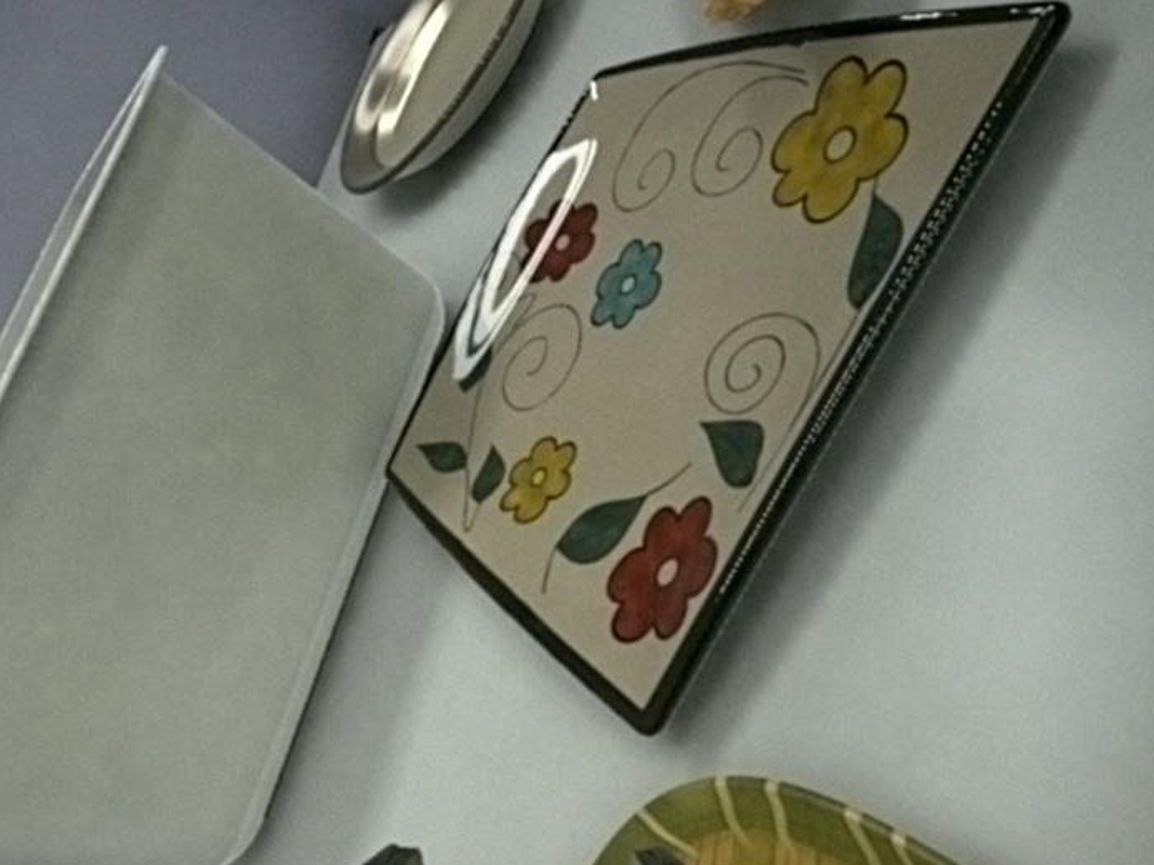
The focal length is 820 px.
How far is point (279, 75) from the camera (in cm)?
73.1
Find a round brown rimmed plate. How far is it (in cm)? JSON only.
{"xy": [496, 2], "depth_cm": 54.1}
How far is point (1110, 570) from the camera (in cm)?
16.1
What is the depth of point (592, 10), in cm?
44.2
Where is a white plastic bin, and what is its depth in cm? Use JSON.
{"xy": [96, 506], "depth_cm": 31.1}
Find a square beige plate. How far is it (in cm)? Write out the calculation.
Pixel: (680, 375)
Edges: (505, 613), (848, 20)
Apparent span = √((848 − 505)² + (613 − 20)²) = 685 px
Actual span ≈ 21.5 cm
Depth = focal length × actual span ÷ apparent span = 820 × 21.5 ÷ 685 = 25.7 cm
